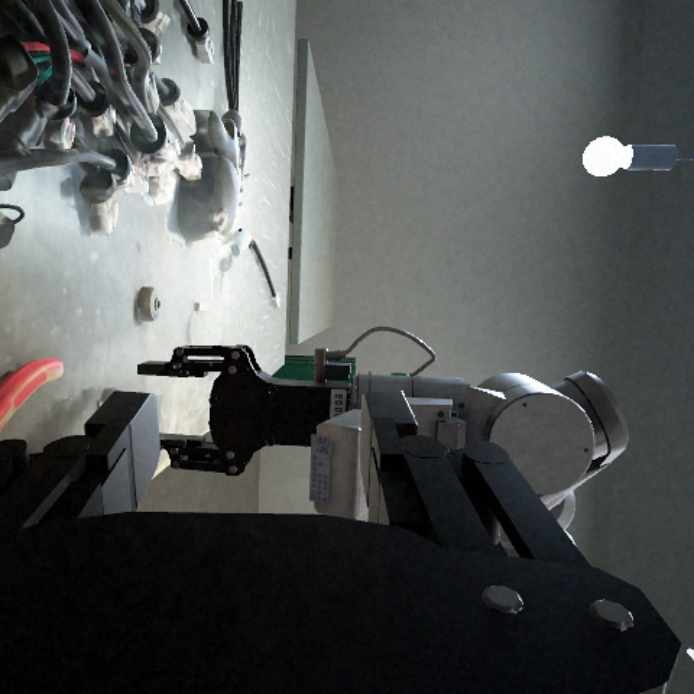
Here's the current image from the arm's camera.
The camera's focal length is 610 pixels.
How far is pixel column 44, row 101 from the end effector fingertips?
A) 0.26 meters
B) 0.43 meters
A
